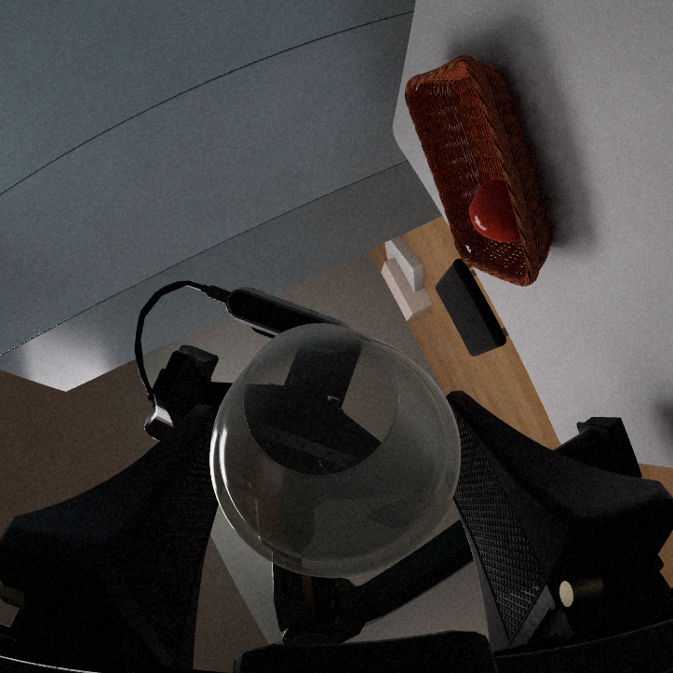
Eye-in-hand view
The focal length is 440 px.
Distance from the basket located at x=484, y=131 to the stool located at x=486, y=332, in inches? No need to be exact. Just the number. 48
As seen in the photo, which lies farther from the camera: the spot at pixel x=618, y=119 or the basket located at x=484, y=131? basket located at x=484, y=131
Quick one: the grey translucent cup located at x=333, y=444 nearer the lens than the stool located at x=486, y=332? yep
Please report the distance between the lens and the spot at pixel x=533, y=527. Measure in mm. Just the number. 68
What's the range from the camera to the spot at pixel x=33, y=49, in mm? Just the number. 391
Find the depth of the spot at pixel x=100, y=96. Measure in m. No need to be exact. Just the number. 0.52
